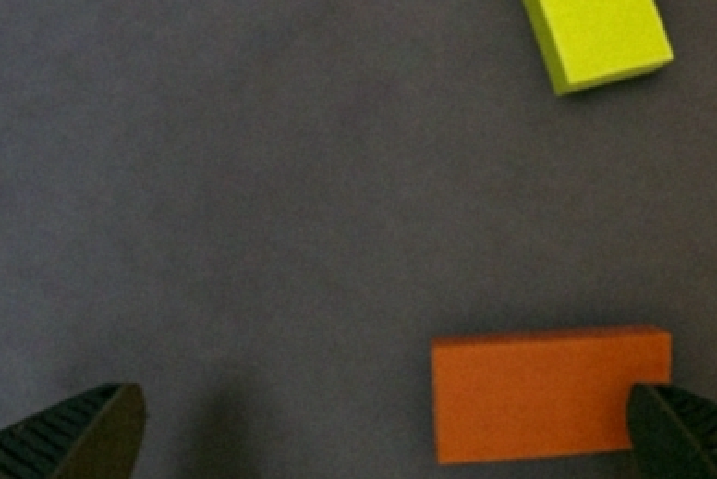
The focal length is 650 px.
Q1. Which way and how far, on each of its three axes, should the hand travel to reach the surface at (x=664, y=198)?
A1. right: 7.1 centimeters, up: 1.9 centimeters and forward: 3.6 centimeters

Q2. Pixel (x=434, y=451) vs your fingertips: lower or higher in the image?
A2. lower

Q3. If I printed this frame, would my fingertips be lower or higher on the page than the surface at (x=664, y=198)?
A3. lower

